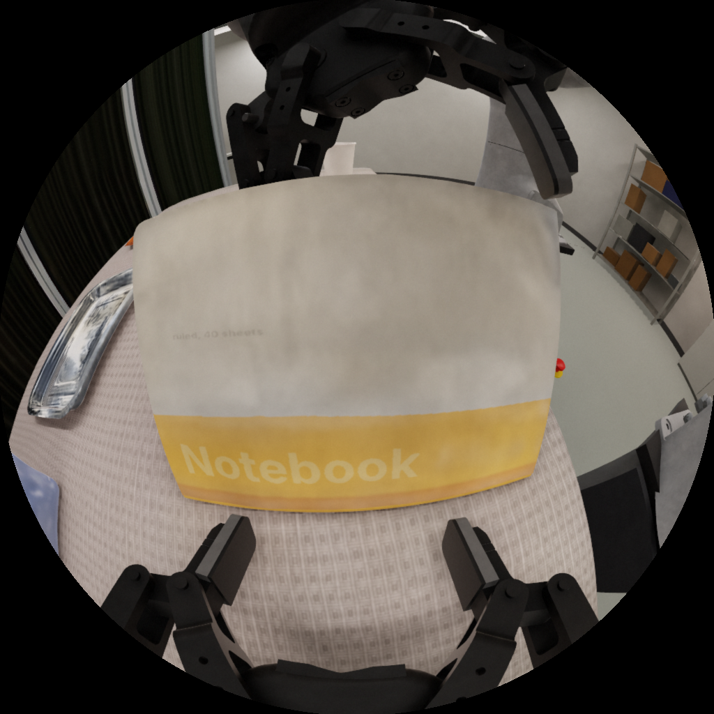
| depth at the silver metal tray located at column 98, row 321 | 0.207 m |
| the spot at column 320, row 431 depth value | 0.097 m |
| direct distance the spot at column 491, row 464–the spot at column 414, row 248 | 0.108 m |
